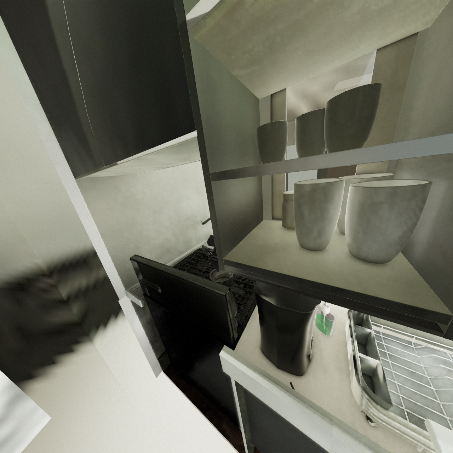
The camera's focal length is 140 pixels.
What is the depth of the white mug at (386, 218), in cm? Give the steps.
Physical size ≈ 15.8 cm
Edge pixels: (383, 263), (390, 179)
Size in the image = √((390 − 383)² + (263 − 179)²) = 84 px
Distance = focal length × physical size / size in the image = 140 × 15.8 / 84 = 26.3 cm
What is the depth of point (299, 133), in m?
0.365
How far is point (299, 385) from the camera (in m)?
0.487
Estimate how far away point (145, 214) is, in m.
1.088
